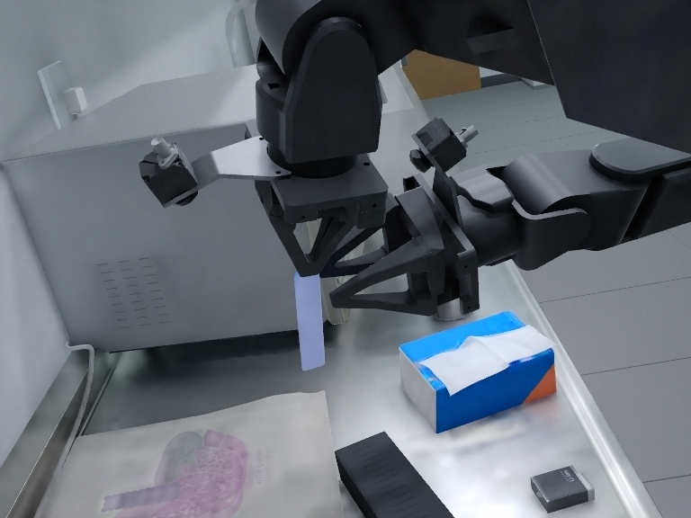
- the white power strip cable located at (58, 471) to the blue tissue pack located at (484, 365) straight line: 45.2 centimeters
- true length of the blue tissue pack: 16.1 centimeters
